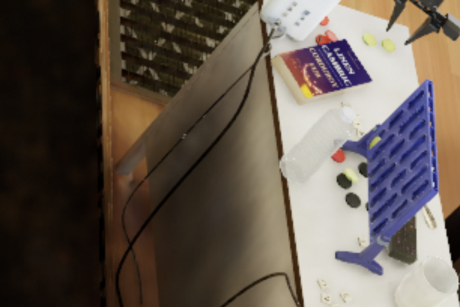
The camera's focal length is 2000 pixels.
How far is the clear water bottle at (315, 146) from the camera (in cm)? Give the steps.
Physical span ≈ 6.2 cm
Edge pixels: (303, 134), (328, 159)
Span in pixels = √((328 − 303)² + (159 − 134)²) = 35 px
Depth = focal length × physical span ÷ span in pixels = 2000 × 6.2 ÷ 35 = 354.3 cm
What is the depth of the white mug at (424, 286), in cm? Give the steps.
Physical span ≈ 7.9 cm
Edge pixels: (410, 271), (440, 303)
Span in pixels = √((440 − 410)² + (303 − 271)²) = 44 px
Depth = focal length × physical span ÷ span in pixels = 2000 × 7.9 ÷ 44 = 359.1 cm
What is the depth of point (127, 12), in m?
4.643
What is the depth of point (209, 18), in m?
4.749
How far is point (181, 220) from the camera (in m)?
3.981
